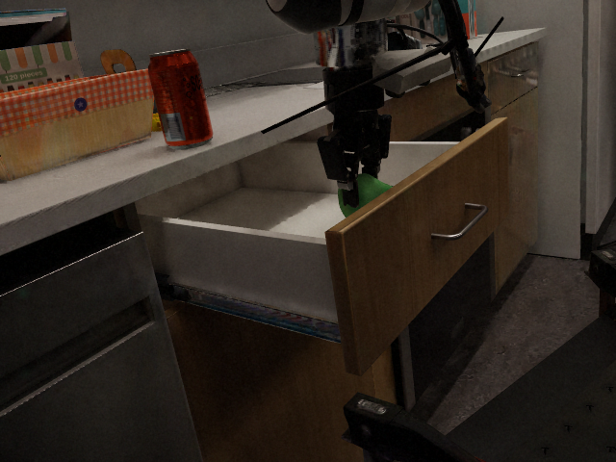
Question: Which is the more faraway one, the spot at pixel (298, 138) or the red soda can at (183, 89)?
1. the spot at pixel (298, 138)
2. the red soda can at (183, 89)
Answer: 1. the spot at pixel (298, 138)

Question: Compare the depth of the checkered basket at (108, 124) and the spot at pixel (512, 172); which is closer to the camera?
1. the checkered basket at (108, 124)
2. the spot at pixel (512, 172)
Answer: 1. the checkered basket at (108, 124)

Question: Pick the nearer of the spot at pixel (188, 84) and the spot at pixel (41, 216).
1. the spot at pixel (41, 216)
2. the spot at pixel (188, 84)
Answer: 1. the spot at pixel (41, 216)

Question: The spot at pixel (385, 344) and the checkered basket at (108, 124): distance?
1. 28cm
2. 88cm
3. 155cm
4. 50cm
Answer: 4. 50cm

